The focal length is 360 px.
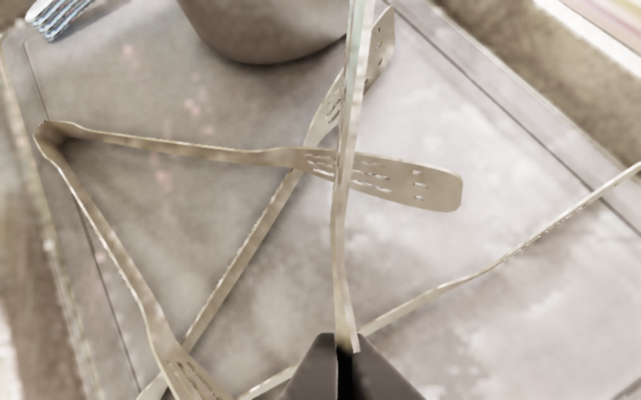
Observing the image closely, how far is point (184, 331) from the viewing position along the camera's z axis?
0.739ft

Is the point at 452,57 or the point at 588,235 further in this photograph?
the point at 452,57

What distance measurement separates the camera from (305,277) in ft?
0.735

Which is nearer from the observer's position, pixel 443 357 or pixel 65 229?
pixel 443 357

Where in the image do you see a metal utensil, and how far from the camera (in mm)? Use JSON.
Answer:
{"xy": [65, 12], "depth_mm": 340}

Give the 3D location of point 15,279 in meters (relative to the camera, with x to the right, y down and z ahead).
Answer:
(-0.195, 0.051, 0.233)

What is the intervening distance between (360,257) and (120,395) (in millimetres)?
167

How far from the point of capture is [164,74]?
30.8 cm

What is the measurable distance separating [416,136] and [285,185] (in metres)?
0.095

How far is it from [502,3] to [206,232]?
251 mm

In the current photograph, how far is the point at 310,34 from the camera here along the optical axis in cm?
26.8

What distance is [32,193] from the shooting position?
0.934 feet

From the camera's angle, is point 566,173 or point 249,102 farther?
point 249,102

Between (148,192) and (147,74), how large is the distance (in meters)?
0.113

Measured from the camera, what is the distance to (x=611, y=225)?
0.205m

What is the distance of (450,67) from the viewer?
0.262m

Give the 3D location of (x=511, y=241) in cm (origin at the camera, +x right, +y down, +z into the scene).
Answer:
(11.0, 2.4, 21.1)

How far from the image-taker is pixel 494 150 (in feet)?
0.766
